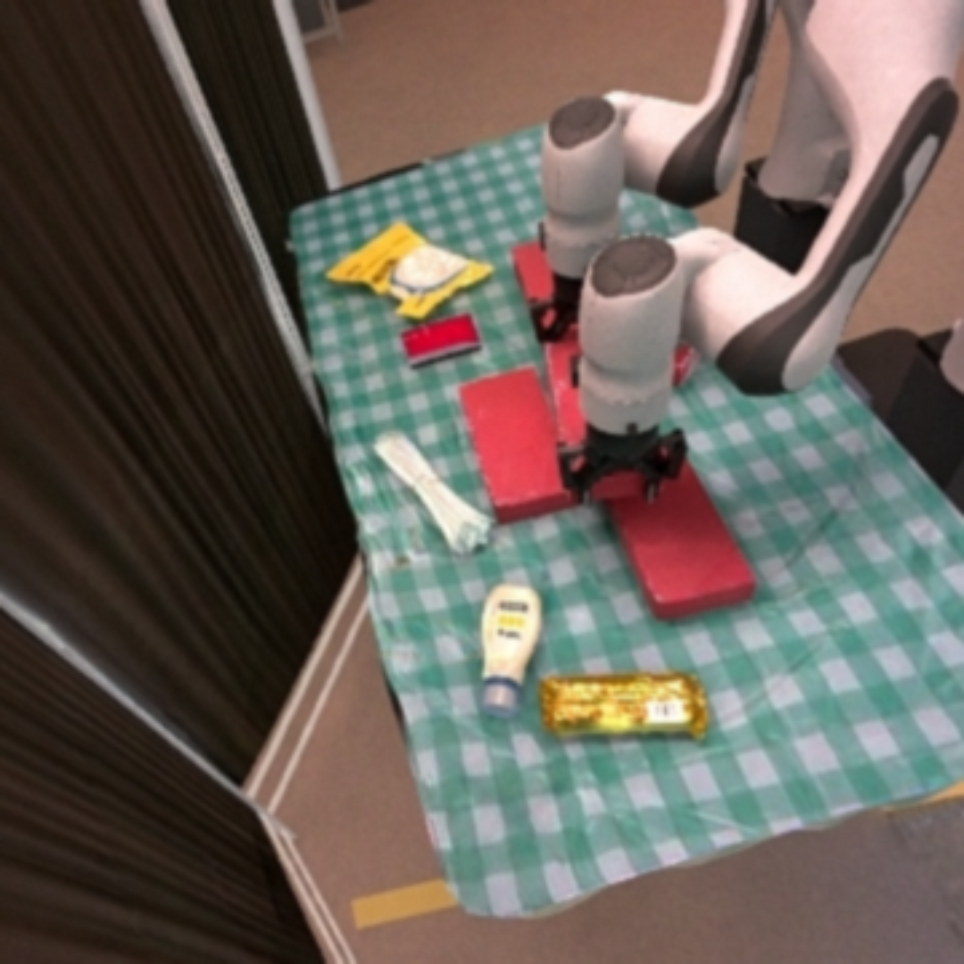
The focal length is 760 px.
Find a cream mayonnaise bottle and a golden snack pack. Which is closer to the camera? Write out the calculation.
Cream mayonnaise bottle: at (520, 622), depth ≈ 89.4 cm
Golden snack pack: at (657, 702), depth ≈ 80.1 cm
Compare the depths: 80.1 < 89.4
Answer: golden snack pack
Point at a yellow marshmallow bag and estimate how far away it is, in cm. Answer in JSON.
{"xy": [392, 258], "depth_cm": 137.3}
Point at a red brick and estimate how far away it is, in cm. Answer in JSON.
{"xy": [520, 483], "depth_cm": 100.9}
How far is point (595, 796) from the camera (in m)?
0.796
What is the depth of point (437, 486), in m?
1.043
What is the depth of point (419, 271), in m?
1.326
